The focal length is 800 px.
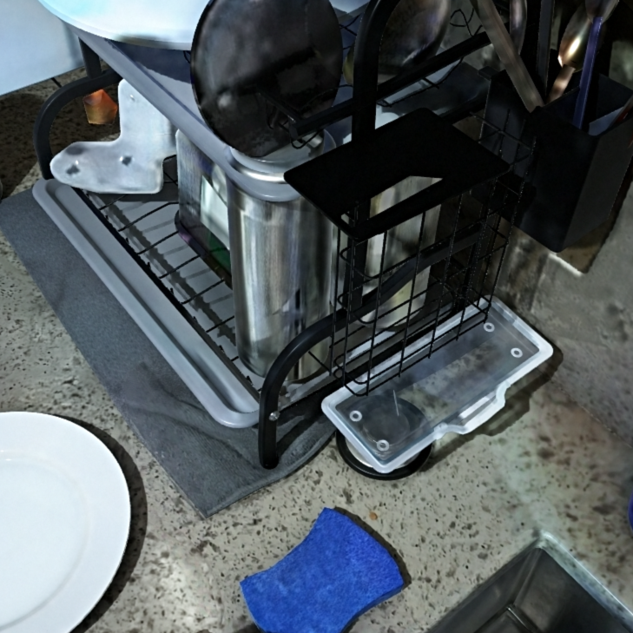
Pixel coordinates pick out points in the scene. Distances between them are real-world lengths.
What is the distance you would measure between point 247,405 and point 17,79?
1.327 feet

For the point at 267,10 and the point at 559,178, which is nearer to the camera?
the point at 267,10

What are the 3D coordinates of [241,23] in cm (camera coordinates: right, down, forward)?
(-4.3, -16.7, 45.5)

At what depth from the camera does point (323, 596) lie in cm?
58.4

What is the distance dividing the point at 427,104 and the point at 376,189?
154 mm

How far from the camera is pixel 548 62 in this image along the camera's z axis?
0.526 metres

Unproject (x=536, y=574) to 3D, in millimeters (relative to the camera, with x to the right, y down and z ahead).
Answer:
(189, 222, 689)

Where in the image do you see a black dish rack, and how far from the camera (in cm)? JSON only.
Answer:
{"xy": [418, 387], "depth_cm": 65.3}

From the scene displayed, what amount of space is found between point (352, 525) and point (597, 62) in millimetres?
380

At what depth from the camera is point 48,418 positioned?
0.683 m

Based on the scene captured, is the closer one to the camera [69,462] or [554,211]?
[554,211]

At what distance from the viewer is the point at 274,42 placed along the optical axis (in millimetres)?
474

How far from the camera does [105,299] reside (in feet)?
2.618

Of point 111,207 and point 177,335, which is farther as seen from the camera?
point 111,207

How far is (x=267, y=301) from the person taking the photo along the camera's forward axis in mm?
588

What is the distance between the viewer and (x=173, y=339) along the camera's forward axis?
0.710m

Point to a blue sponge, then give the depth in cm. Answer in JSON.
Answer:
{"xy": [332, 597], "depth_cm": 58.3}

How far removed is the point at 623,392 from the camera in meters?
0.669

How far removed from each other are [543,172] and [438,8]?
0.123 m
